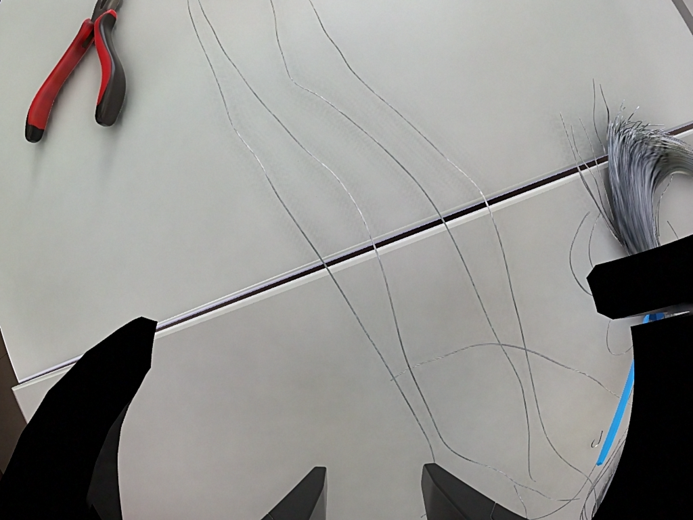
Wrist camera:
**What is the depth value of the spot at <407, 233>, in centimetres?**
86.3

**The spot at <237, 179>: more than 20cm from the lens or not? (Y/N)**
N

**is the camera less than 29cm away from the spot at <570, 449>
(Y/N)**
Y

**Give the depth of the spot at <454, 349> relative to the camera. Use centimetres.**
13.4

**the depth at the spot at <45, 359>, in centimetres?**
14.9

